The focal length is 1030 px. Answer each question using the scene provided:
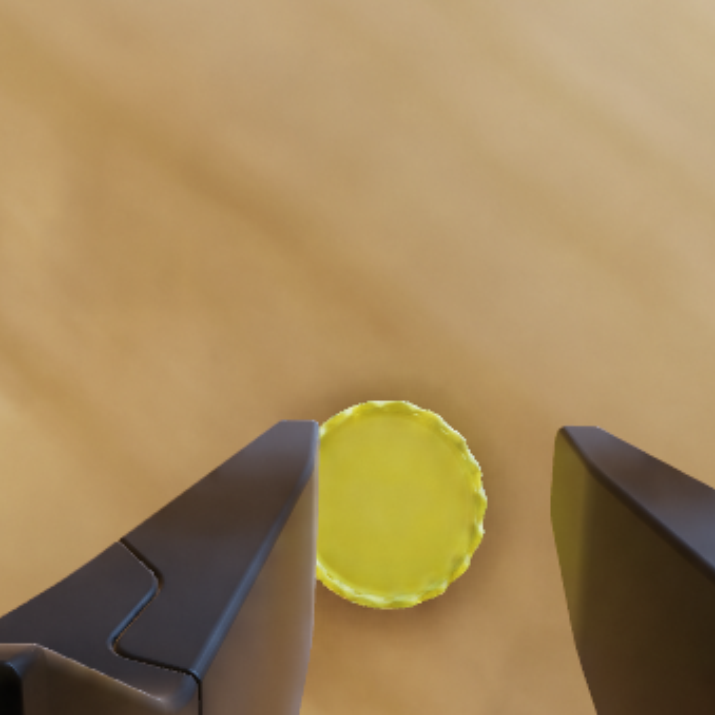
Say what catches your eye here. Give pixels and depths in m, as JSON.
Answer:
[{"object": "yellow disc", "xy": [410, 488], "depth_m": 0.174}]

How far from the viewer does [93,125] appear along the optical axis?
179mm

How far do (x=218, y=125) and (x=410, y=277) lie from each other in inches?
1.74

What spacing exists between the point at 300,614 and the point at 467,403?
9.6cm

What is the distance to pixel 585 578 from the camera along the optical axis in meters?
0.096

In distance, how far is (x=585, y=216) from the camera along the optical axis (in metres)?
0.192

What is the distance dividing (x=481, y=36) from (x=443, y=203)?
0.117 ft

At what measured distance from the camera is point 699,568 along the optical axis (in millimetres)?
73

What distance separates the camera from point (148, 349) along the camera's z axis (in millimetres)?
175

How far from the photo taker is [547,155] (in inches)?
7.58

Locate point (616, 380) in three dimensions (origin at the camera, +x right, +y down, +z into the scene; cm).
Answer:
(4.6, 0.3, 18.8)

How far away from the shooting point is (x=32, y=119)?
178 millimetres

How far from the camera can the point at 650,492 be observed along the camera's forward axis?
86 mm

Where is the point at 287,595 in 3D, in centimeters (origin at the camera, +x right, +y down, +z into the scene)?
(-0.5, 1.8, 8.3)
